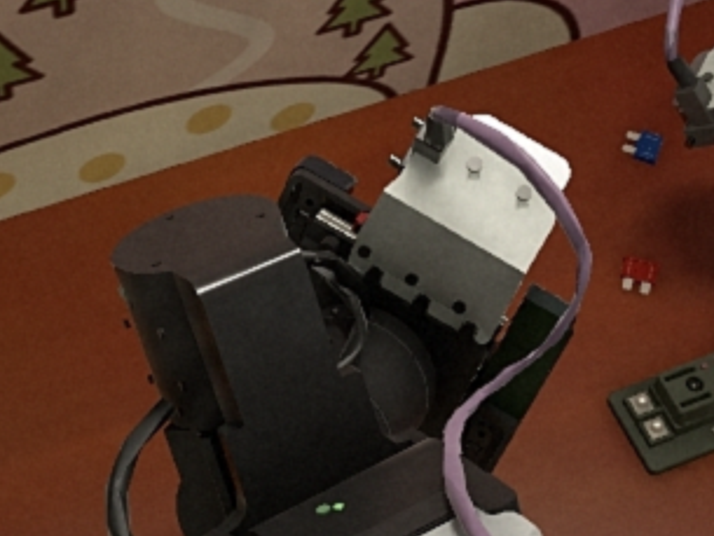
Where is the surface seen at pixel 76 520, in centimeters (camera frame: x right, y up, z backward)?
(-13.2, -11.9, -96.1)

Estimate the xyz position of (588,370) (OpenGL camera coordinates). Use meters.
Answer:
(0.118, -0.052, -1.023)

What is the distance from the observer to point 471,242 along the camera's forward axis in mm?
701

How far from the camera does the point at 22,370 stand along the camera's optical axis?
3.301 ft

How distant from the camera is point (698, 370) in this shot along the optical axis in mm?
994

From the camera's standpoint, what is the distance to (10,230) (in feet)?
3.456

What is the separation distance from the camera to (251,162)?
1087 mm

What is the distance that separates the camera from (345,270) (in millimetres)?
719

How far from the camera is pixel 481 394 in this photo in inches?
26.65

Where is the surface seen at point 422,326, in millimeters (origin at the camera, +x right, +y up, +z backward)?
(24, -22, -741)

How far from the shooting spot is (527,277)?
3.457 feet

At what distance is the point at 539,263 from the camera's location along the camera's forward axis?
3.475 feet
